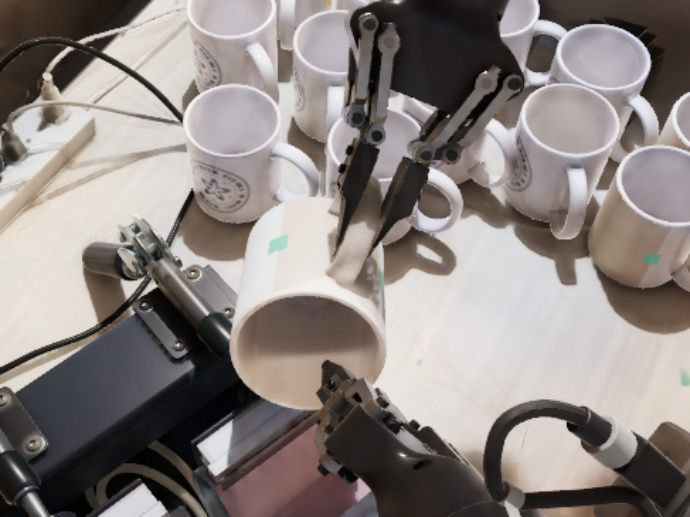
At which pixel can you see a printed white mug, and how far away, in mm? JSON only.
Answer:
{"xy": [235, 146], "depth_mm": 893}

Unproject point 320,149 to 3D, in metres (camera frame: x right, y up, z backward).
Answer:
(-0.024, 0.106, -0.916)

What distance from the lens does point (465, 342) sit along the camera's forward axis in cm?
80.5

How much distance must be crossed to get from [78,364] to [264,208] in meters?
0.263

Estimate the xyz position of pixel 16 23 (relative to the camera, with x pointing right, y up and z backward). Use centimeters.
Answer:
(-37.9, 27.1, -106.8)

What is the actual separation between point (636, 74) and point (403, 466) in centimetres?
60.5

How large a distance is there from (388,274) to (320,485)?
0.753 feet

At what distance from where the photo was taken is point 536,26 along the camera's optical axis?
899 millimetres

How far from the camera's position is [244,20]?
94.4 cm

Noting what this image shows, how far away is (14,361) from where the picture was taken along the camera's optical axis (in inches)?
30.05

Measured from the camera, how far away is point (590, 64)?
92.3cm

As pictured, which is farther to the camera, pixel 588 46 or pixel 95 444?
pixel 588 46

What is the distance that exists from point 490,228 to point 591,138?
123mm

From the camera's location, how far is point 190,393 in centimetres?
66.4

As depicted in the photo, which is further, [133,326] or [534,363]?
[534,363]

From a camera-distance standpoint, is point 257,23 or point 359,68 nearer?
point 359,68

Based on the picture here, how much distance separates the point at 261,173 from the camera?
0.813 metres

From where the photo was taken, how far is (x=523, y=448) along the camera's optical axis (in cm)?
75.4
